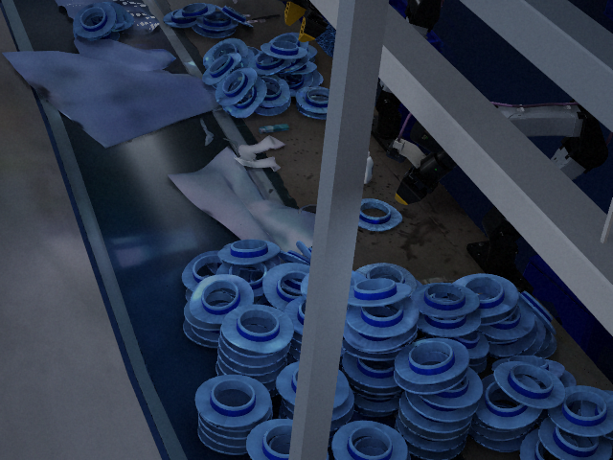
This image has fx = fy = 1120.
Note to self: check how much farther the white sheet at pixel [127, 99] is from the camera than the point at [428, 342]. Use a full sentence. With the point at [428, 342] set to zero depth, the white sheet at pixel [127, 99] sits at 100 centimetres.
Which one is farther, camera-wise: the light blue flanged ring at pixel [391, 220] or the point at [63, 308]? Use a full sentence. Between the light blue flanged ring at pixel [391, 220] and the point at [63, 308], the greater distance from the camera belongs to the light blue flanged ring at pixel [391, 220].
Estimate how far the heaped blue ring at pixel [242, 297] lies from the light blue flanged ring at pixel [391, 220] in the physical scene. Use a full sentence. The direct distance between the light blue flanged ring at pixel [391, 220] and the heaped blue ring at pixel [242, 297] works out to 56 centimetres.
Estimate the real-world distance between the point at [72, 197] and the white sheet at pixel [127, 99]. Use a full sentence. A straight line from the point at [72, 197] to the white sheet at pixel [127, 99] would be 49 centimetres long.
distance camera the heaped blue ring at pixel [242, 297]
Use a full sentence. The distance between the lens and the heaped blue ring at pixel [242, 297] is 225 centimetres.
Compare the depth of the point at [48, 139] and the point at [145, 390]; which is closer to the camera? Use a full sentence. Looking at the point at [48, 139] and the point at [145, 390], the camera sits closer to the point at [145, 390].
